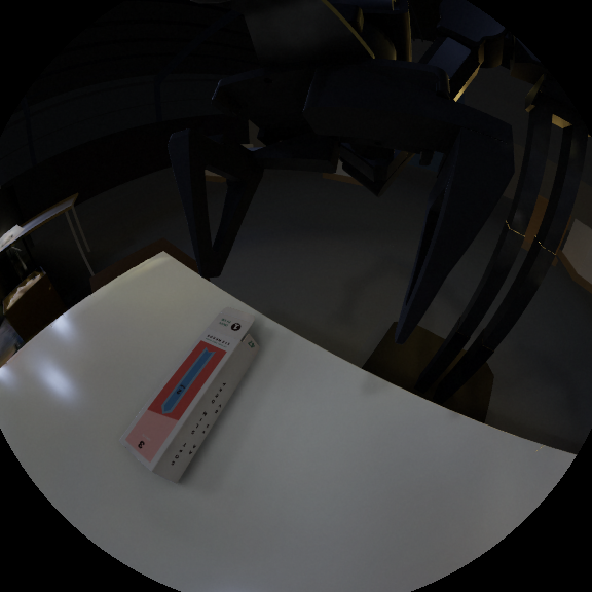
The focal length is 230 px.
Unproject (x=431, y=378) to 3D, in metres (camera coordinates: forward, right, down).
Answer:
(0.685, 0.485, 0.305)

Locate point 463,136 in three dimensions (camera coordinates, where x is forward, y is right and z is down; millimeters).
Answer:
(39, 47, -43)

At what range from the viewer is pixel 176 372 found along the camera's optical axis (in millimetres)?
201

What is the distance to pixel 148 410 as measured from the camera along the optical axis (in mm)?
164

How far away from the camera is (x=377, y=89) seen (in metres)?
0.047

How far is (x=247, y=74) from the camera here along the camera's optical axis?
0.062 metres

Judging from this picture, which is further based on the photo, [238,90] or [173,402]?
[173,402]

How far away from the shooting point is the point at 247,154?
11.5 cm

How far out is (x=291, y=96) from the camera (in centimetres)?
7.4

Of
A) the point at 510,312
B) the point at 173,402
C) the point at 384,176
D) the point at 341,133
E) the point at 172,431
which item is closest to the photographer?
the point at 341,133

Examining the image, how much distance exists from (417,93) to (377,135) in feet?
0.074

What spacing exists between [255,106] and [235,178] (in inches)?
1.76

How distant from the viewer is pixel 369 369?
85.3 centimetres

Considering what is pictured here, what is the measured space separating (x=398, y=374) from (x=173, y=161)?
3.143 ft

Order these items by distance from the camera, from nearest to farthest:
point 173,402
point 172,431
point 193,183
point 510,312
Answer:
1. point 193,183
2. point 172,431
3. point 173,402
4. point 510,312

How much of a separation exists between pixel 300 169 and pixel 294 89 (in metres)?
0.057

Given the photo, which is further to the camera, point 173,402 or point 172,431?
point 173,402

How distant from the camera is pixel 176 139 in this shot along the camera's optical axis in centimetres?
8.0

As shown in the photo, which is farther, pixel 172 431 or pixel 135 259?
pixel 135 259

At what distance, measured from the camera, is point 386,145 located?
100 millimetres

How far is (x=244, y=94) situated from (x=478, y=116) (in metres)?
0.098

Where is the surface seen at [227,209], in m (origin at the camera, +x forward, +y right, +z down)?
(0.126, -0.041, -0.052)

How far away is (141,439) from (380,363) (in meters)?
0.889
